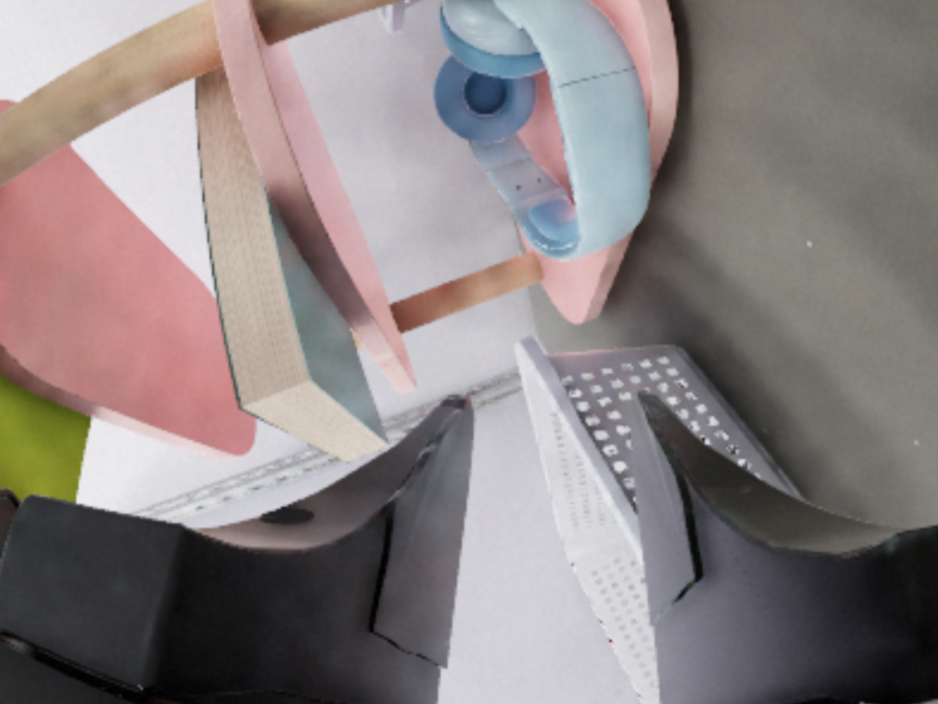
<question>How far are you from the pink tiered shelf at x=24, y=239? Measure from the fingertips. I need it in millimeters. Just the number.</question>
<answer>288</answer>
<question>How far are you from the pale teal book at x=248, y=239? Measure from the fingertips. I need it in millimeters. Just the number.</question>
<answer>124</answer>
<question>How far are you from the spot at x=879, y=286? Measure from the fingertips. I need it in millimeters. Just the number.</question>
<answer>132</answer>
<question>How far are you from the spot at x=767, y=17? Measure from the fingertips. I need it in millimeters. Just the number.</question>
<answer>158</answer>
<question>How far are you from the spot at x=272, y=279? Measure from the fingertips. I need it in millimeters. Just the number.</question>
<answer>105</answer>
